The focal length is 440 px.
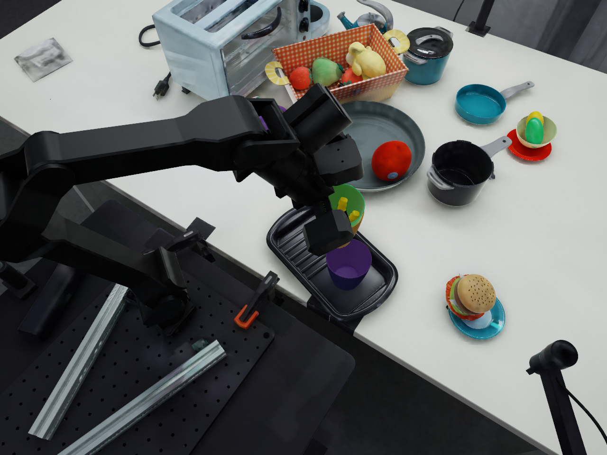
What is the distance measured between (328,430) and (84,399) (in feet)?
2.983

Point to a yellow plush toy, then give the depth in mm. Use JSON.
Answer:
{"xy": [371, 68], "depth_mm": 1011}

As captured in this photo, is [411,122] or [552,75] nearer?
[411,122]

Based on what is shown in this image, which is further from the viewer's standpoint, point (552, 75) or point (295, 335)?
point (552, 75)

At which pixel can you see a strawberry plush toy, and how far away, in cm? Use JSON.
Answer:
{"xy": [297, 78], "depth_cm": 105.2}

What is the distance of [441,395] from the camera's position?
57.35 inches

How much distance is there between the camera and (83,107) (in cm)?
107.7

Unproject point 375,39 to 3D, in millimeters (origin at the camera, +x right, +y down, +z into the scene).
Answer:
(173, -455, 1068)

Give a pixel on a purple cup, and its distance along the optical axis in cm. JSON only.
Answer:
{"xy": [344, 265], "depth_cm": 83.5}

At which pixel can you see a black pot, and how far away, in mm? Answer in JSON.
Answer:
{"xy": [445, 174], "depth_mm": 949}

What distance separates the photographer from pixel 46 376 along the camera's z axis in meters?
0.719

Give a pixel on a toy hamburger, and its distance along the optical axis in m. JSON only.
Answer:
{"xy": [464, 295], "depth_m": 0.733}

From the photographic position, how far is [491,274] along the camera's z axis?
829 mm

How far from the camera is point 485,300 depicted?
73.0cm

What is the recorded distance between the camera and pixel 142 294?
61.9 cm

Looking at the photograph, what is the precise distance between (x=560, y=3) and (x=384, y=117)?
0.946 m

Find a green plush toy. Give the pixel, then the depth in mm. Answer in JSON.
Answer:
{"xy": [327, 74], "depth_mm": 1055}

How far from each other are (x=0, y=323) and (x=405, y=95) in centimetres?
97.2

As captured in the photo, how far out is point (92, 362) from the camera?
722 millimetres

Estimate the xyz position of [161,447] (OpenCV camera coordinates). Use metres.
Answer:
(-0.212, 0.329, 0.661)

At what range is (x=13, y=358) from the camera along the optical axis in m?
0.746

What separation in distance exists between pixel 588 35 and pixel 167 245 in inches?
62.47

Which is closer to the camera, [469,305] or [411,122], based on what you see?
[469,305]
